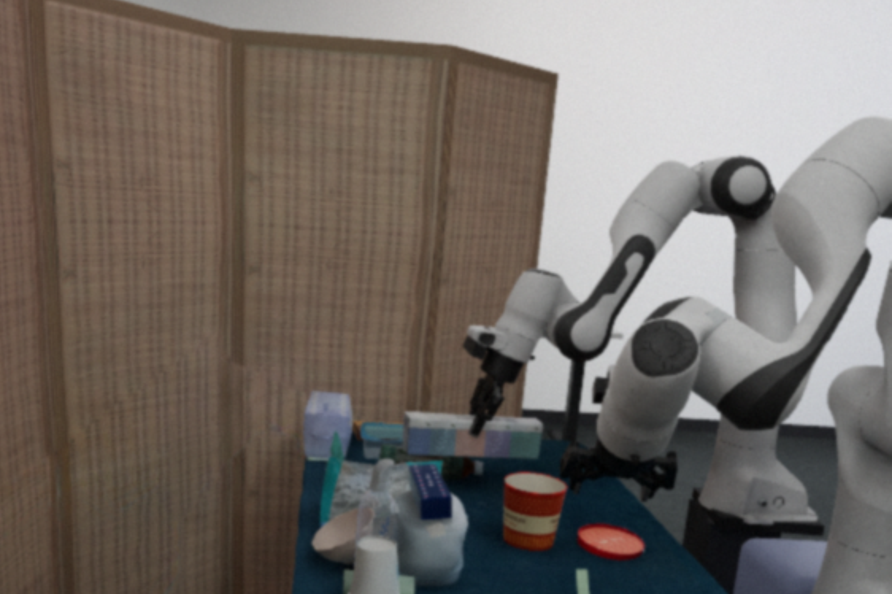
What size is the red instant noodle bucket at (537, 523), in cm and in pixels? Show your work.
Actual span ~ 14.5 cm
Opposite edges: (519, 547), (538, 473)
Span in the image = sqrt((538 - 519)**2 + (547 - 473)**2) = 76 px
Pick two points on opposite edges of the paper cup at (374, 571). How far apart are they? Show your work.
Actual span ~ 6.1 cm
Opposite edges: (354, 571), (398, 571)
Span in the image = 398 - 354 = 44 px
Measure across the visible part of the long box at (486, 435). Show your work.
Actual span ~ 27.4 cm
Opposite edges: (403, 433), (540, 437)
Span in the image = sqrt((540 - 403)**2 + (437 - 433)**2) = 137 px
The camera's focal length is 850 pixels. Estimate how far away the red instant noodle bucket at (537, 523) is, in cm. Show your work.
Distance from the camera = focal length * actual span / span in the image = 850 * 14.5 / 76 = 162.2 cm
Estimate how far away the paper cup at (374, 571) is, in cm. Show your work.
Distance from the camera = focal length * actual span / span in the image = 850 * 6.1 / 44 = 117.8 cm
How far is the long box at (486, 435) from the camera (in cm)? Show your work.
Distance from the camera = focal length * actual span / span in the image = 850 * 27.4 / 137 = 170.0 cm
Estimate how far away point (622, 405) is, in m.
0.960
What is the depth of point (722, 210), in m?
1.571
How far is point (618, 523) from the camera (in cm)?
165.9
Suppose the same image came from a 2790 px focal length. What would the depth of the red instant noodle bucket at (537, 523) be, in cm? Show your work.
Distance from the camera = focal length * actual span / span in the image = 2790 * 14.5 / 76 = 532.3 cm
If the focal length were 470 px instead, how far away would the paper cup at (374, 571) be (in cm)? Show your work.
Distance from the camera = focal length * actual span / span in the image = 470 * 6.1 / 44 = 65.2 cm
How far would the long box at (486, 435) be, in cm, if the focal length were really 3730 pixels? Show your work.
Distance from the camera = focal length * actual span / span in the image = 3730 * 27.4 / 137 = 746.0 cm
